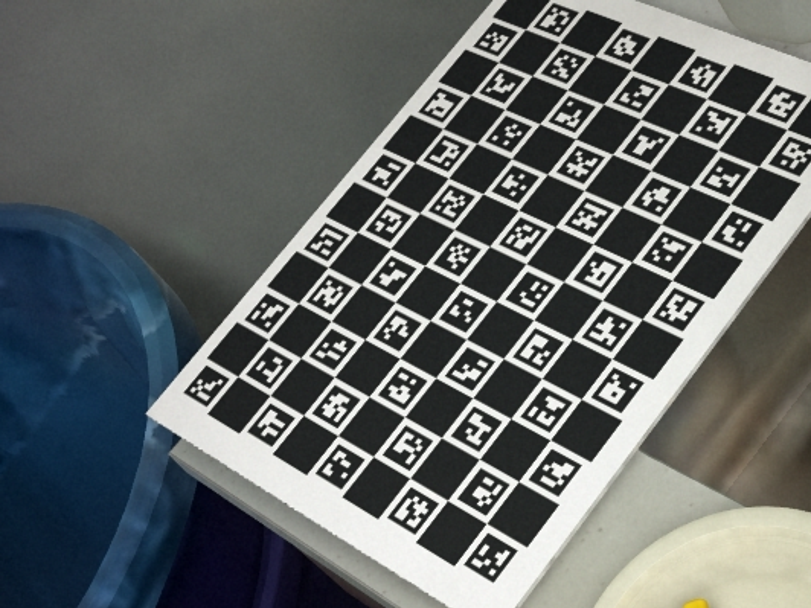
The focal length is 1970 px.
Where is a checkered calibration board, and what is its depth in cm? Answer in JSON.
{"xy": [430, 285], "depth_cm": 122.2}
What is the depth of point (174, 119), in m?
1.908
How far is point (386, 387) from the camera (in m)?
1.188
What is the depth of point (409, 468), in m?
1.149
